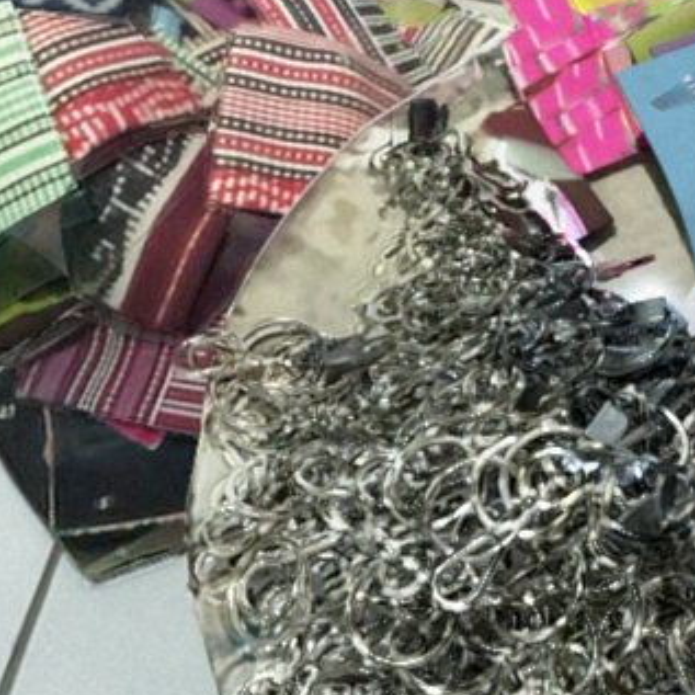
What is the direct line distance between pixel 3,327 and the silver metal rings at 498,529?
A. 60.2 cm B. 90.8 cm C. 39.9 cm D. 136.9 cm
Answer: C
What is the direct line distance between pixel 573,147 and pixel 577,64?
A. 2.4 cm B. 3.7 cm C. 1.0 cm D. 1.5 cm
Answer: B
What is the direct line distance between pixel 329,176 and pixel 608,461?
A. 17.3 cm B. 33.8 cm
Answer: A
